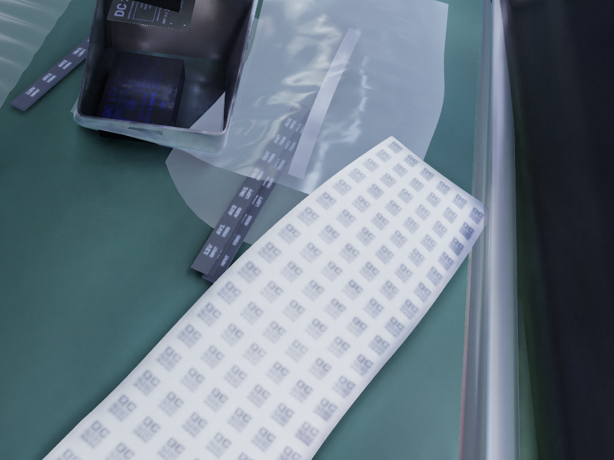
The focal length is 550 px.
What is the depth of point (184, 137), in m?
0.373
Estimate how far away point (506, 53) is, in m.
0.483
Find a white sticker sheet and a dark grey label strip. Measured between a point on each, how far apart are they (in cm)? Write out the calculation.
White sticker sheet: at (285, 340), depth: about 33.6 cm
Dark grey label strip: at (247, 186), depth: about 39.8 cm
Gap across the image: about 10.2 cm
Depth gap = 39.8 - 33.6 = 6.2 cm
Distance = sqrt(gap across the image^2 + depth gap^2) = sqrt(10.2^2 + 6.2^2) = 11.9 cm
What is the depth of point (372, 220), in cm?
36.5
